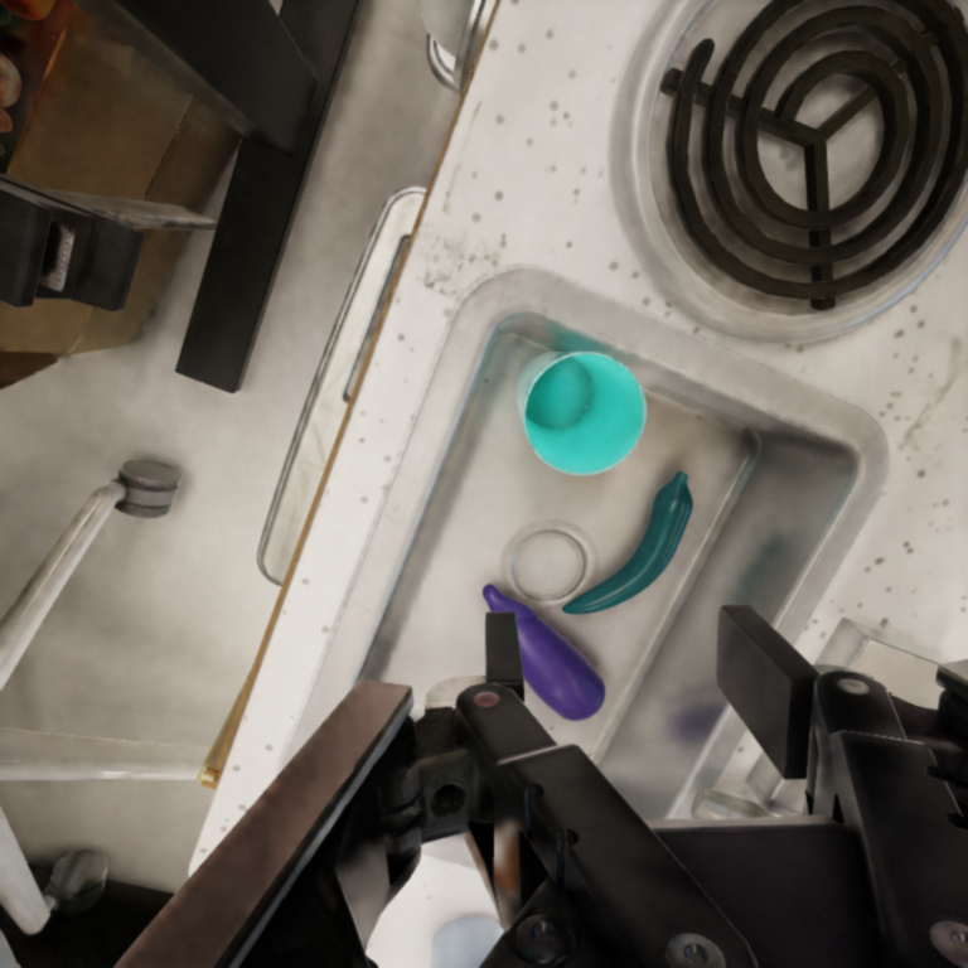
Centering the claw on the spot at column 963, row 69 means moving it twelve centimetres to the right and fifteen centimetres up.
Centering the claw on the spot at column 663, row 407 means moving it six centimetres to the right and three centimetres up.
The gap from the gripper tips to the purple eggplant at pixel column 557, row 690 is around eighteen centimetres.
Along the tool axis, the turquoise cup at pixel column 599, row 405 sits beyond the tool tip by sixteen centimetres.
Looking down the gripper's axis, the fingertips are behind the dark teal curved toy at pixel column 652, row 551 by sixteen centimetres.
